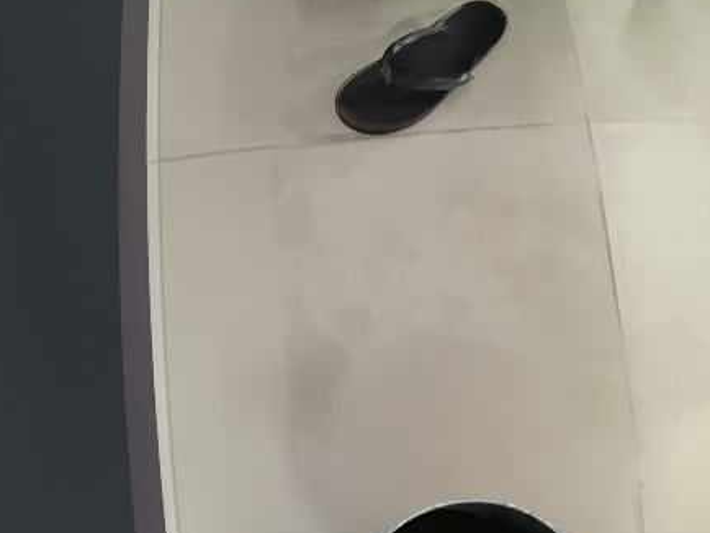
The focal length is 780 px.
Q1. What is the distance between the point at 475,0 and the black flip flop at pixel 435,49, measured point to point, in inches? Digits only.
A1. 4.2

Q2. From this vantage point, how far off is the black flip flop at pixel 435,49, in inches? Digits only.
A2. 43.1

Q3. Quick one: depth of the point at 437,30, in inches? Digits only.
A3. 42.9

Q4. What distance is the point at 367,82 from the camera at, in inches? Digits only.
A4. 42.8

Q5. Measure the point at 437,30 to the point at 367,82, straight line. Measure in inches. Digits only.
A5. 5.0

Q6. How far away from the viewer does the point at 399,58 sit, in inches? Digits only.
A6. 43.1

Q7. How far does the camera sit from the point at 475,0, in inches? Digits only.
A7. 43.9

